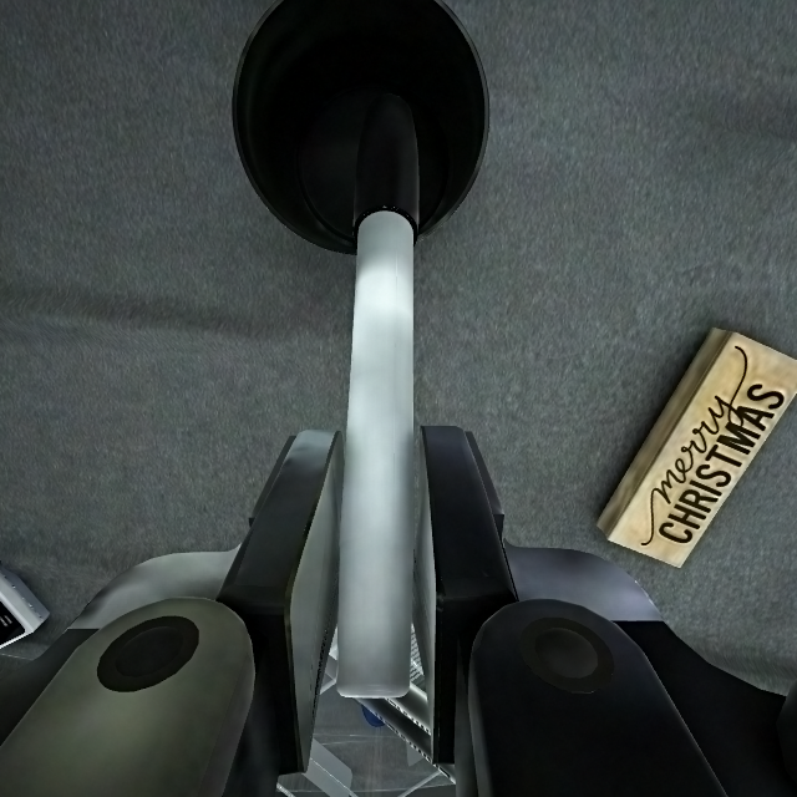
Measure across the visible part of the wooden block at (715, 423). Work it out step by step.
Physical size ≈ 13.5 cm
Opposite edges: (638, 552), (763, 345)
Size in the image = √((763 - 638)² + (552 - 345)²) = 242 px
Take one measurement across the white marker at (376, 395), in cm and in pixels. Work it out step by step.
Physical size ≈ 1.0 cm
Opposite edges: (348, 395), (413, 396)
Size in the image = √((413 - 348)² + (396 - 395)²) = 65 px
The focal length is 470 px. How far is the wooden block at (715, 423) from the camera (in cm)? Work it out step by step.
Distance from the camera = focal length × physical size / size in the image = 470 × 13.5 / 242 = 26.2 cm
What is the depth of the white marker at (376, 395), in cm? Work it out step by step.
Distance from the camera = focal length × physical size / size in the image = 470 × 1.0 / 65 = 7.2 cm
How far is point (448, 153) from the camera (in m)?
0.220
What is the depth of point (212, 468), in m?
0.298
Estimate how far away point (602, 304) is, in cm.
27.1
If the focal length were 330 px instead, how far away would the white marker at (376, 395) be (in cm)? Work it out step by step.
Distance from the camera = focal length × physical size / size in the image = 330 × 1.0 / 65 = 5.1 cm
